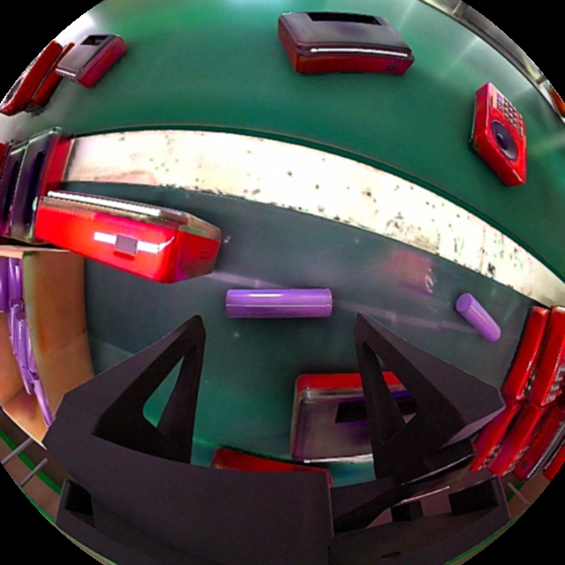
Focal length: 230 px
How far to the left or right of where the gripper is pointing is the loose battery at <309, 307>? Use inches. 0.7 inches to the right.
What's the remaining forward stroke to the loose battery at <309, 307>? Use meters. 0.025 meters.
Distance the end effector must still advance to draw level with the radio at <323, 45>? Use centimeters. 10.9 centimeters.
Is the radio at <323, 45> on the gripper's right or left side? Right.
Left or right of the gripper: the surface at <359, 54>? Right.
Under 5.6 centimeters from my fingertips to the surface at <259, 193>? No.
